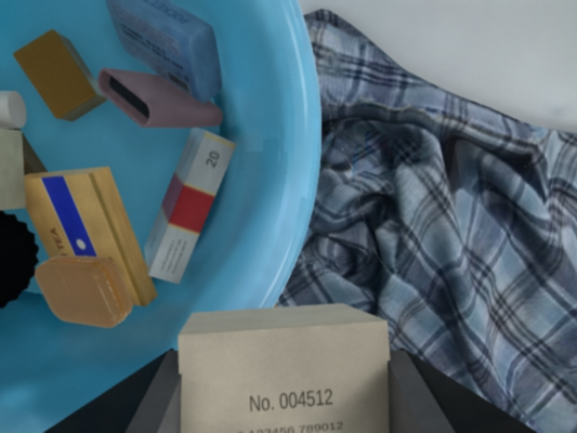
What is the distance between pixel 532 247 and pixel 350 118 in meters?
0.155

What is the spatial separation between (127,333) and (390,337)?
171mm

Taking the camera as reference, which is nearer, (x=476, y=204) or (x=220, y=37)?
(x=220, y=37)

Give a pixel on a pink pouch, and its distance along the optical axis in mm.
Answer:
(166, 102), 236 mm

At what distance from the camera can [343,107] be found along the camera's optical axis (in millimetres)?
285

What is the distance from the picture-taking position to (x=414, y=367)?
0.104 m

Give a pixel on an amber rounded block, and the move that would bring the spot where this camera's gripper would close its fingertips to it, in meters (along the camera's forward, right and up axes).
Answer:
[75, 300], offset (0.138, -0.127, -0.003)

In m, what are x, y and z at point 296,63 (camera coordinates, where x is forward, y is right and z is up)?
(0.186, 0.003, 0.066)

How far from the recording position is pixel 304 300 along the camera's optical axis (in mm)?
316

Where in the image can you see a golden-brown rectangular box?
(75, 100)

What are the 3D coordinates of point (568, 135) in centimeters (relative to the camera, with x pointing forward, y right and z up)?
(31.2, 19.9, 5.7)

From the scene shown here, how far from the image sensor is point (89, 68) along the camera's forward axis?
28.7 centimetres

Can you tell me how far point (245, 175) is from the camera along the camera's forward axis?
240 millimetres

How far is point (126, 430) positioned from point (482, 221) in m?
0.271

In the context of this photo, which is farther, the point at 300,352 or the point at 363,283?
the point at 363,283

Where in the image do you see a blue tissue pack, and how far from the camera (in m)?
[159, 33], 0.231 m

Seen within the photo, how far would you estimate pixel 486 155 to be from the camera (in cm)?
29.8

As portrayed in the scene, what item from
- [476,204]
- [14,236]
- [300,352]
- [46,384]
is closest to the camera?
[300,352]

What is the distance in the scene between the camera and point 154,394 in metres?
0.092

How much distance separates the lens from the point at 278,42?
0.185 metres

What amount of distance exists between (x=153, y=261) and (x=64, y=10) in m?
0.178
